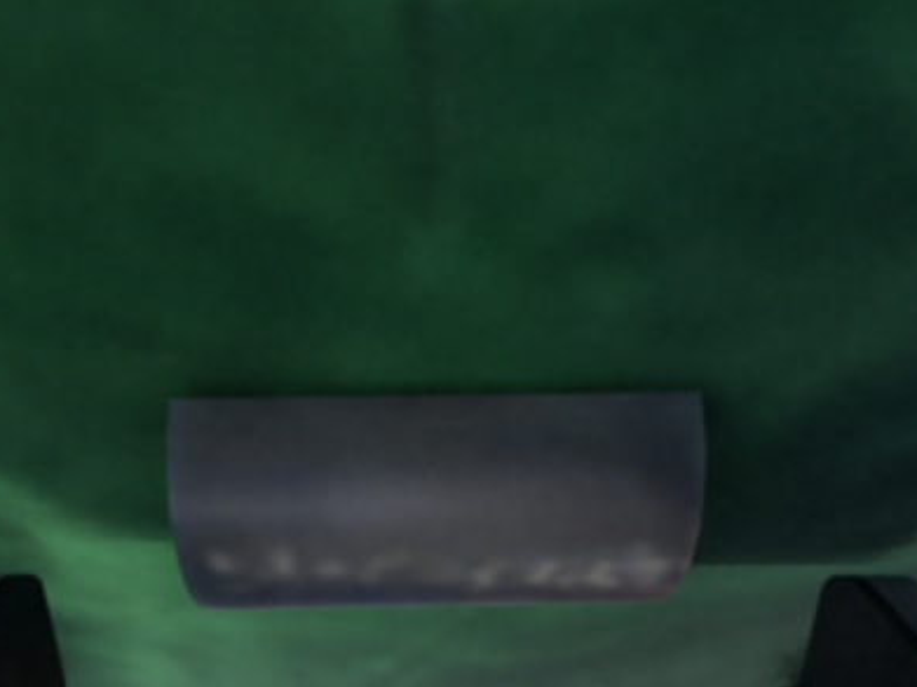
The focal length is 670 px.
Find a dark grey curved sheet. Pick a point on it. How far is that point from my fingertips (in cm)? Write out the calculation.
Where the fingertips would meet: pixel (431, 600), depth ≈ 8.1 cm
Dark grey curved sheet: pixel (320, 535), depth ≈ 8.5 cm
Forward = object depth − fingertip depth = 8.5 − 8.1 = 0.4 cm
Right of the fingertips ≈ -1.4 cm
Down from the fingertips ≈ -0.7 cm
Distance = √(forward² + right² + down²) = √(0.4² + (-1.4)² + (-0.7)²) = 1.6 cm
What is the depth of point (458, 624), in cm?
12.8
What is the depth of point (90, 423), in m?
0.088
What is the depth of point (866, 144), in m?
0.065
